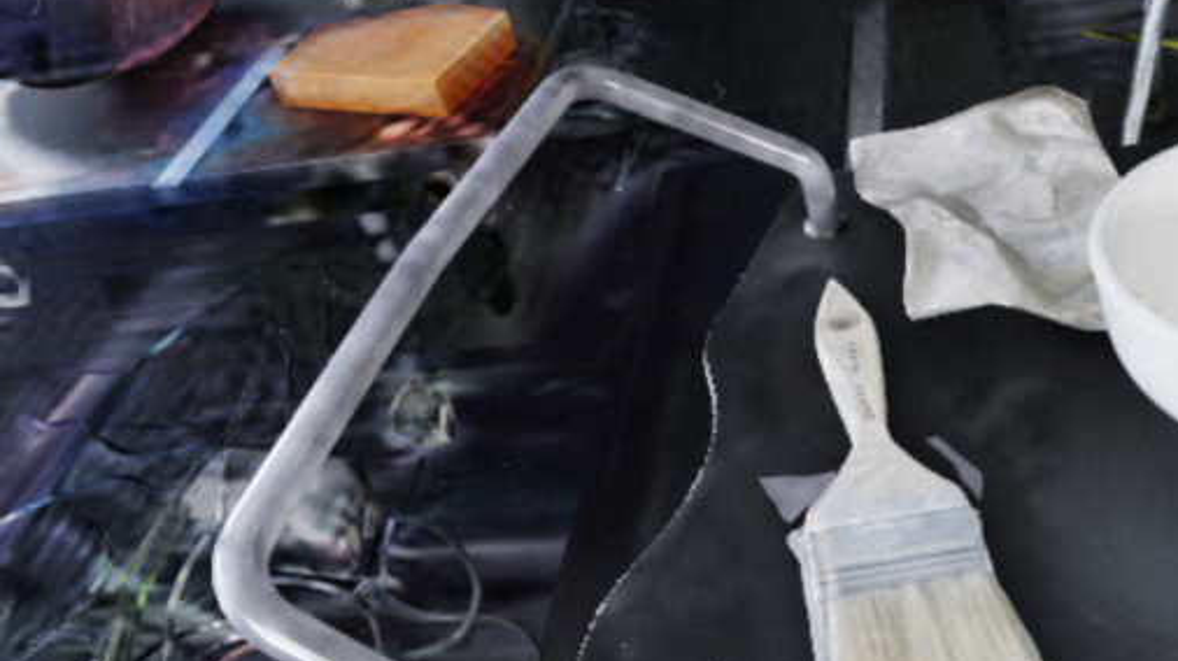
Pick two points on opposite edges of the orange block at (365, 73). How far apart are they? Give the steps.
Physical span ≈ 20.6 cm
Opposite edges: (274, 90), (514, 48)
Span in pixels = √((514 - 274)² + (90 - 48)²) = 244 px
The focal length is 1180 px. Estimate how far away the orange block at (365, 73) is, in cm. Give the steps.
Distance from the camera = focal length · physical span / span in pixels = 1180 · 20.6 / 244 = 99.6 cm
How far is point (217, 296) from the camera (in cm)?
193.5
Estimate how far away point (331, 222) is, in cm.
205.9
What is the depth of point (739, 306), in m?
0.47
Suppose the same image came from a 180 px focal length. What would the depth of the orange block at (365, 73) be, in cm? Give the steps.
Distance from the camera = focal length · physical span / span in pixels = 180 · 20.6 / 244 = 15.2 cm
